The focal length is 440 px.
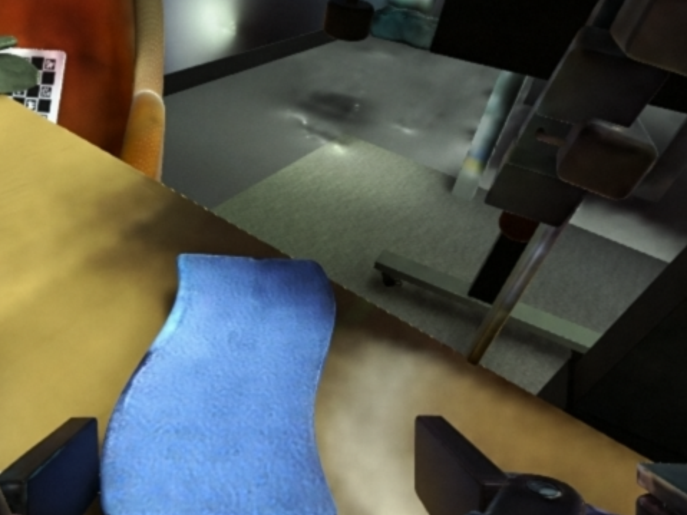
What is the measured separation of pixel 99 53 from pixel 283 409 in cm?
66.0

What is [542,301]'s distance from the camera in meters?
1.44

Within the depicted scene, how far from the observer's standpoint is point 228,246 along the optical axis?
0.22 m

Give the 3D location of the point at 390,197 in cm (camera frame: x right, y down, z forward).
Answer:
(15.8, -22.1, 175.2)

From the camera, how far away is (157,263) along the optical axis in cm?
20.0

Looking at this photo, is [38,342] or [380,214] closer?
[38,342]

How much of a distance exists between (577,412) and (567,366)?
0.04m

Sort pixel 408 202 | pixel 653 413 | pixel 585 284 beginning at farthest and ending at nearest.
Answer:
pixel 408 202, pixel 585 284, pixel 653 413

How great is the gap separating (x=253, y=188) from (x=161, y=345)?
154.8 centimetres

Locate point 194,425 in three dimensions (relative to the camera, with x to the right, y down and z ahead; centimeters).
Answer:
(-4.4, 5.0, 12.3)

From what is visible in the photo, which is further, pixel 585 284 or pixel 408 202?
pixel 408 202

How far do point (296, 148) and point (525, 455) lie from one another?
186.9 cm

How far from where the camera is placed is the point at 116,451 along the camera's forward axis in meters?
0.11

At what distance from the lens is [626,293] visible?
1543 mm

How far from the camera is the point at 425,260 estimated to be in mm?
1488

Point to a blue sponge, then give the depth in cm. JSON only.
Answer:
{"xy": [168, 454], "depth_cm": 11.5}

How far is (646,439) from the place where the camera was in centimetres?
31.4

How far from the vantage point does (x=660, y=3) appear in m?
0.11
